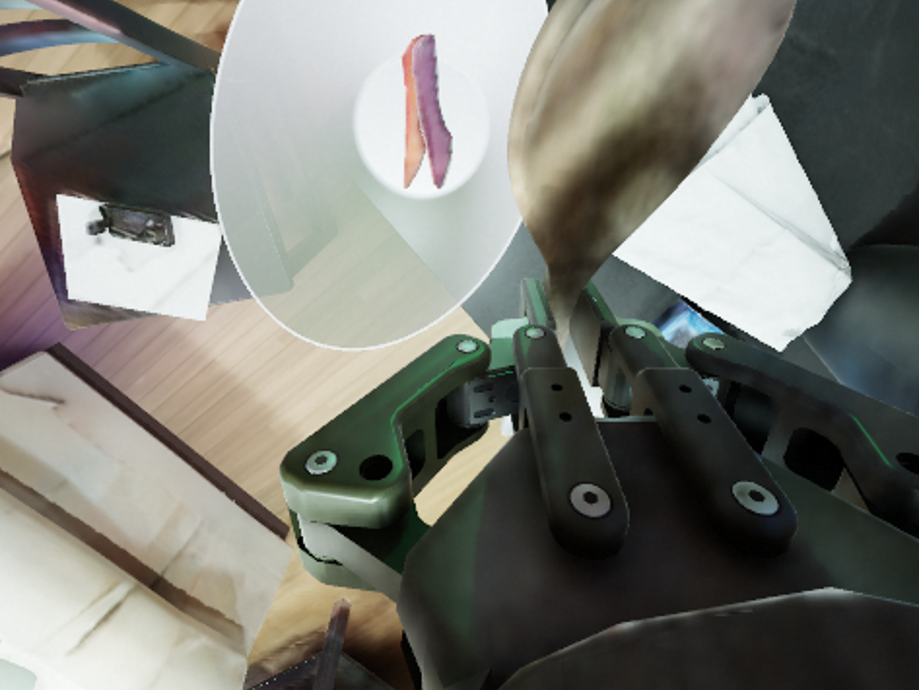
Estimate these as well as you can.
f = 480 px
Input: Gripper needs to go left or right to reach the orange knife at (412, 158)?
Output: Left.
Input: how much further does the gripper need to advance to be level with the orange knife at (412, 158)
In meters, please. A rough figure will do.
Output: 0.42 meters.
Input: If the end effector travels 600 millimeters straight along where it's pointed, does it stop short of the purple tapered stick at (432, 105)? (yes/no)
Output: No.
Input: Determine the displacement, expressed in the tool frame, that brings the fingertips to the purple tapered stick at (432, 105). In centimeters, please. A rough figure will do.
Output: 7 centimeters to the left, 4 centimeters up, 38 centimeters forward.
